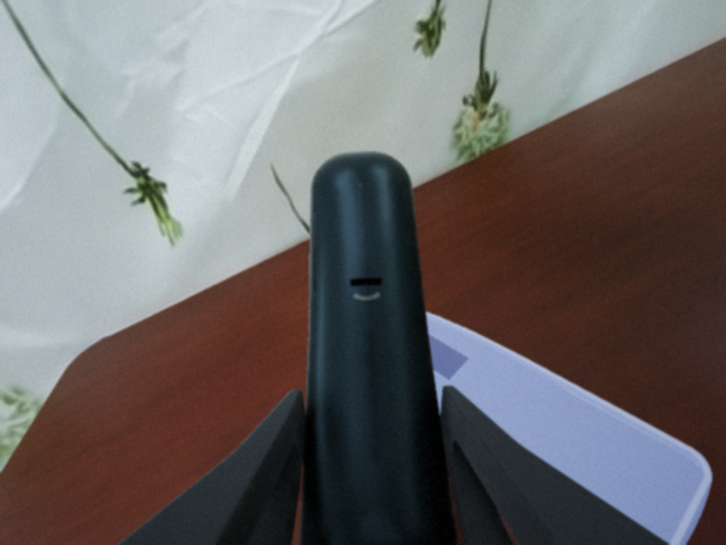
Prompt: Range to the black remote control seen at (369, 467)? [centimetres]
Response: 9.3 centimetres

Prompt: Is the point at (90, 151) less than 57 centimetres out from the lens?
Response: yep

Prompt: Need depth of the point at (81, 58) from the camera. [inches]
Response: 9.8 inches

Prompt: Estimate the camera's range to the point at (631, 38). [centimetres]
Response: 38.1 centimetres

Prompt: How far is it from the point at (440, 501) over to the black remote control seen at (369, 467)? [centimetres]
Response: 2.1 centimetres

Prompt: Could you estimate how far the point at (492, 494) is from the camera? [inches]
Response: 2.6 inches

